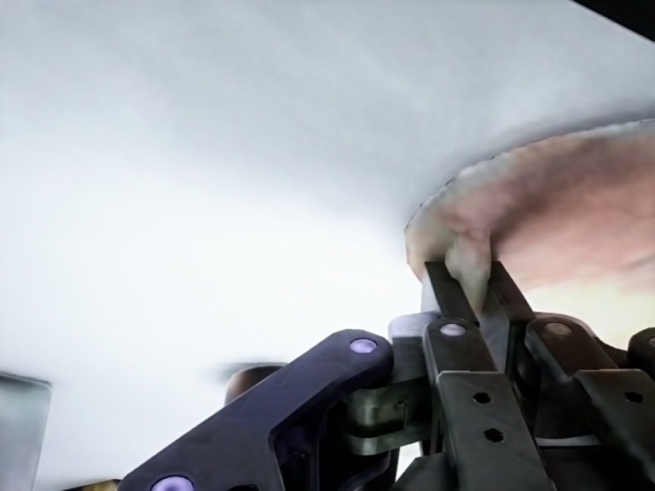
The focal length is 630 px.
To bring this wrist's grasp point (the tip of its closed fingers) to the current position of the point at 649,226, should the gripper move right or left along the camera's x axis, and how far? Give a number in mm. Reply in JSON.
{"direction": "right", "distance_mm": 44}

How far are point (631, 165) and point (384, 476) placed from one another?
198mm

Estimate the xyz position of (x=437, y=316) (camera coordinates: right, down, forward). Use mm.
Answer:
(25, 16, 144)

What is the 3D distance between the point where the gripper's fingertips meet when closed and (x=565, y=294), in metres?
0.041

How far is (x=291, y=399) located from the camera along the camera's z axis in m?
0.103

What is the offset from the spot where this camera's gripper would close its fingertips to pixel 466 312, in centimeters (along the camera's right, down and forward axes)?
(-0.5, 0.1, -3.4)

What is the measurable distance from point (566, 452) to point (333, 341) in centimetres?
4.6

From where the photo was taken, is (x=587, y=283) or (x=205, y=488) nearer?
(x=205, y=488)

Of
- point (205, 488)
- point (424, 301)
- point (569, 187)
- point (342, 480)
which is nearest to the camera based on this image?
point (205, 488)

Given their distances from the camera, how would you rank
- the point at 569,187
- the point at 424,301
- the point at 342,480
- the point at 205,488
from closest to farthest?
1. the point at 205,488
2. the point at 342,480
3. the point at 569,187
4. the point at 424,301

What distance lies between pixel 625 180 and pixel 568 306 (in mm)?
71

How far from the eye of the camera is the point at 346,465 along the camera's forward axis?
0.401 feet

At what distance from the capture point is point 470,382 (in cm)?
10.0

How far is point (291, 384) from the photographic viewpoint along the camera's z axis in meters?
0.108

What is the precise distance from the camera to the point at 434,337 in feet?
0.400

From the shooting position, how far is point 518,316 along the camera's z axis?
136 mm

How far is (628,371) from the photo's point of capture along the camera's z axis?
0.103 m

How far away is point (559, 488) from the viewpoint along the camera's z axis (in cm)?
8.7

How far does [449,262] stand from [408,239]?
1.2cm

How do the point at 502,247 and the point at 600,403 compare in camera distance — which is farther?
the point at 502,247

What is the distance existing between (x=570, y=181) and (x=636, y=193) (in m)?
0.016

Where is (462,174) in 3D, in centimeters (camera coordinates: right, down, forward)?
(3.0, -1.6, 13.7)

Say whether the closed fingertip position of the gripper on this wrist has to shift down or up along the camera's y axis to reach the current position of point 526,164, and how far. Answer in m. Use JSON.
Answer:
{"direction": "up", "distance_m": 0.031}

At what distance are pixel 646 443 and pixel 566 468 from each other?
12mm

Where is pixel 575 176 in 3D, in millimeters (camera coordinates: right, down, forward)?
(55, -15, 138)

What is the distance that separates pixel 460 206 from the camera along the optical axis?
0.145m

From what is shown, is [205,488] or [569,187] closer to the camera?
[205,488]
